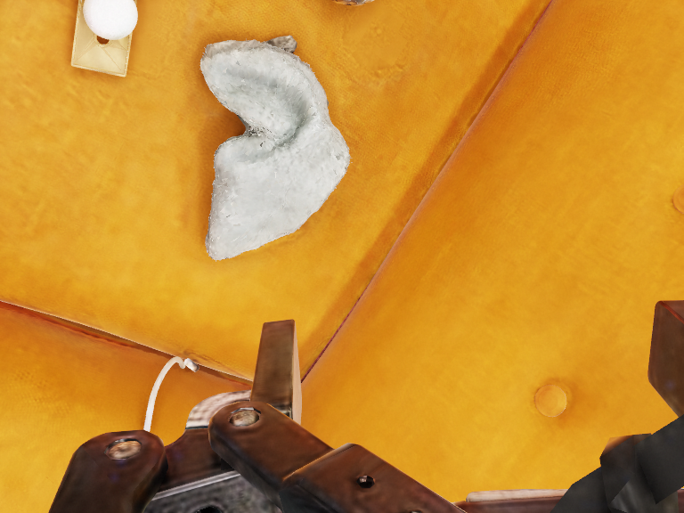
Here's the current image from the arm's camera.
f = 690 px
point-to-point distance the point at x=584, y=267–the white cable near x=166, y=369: 361 mm
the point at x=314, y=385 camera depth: 642 mm
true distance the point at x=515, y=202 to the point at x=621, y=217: 84 mm
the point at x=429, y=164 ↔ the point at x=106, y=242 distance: 301 mm
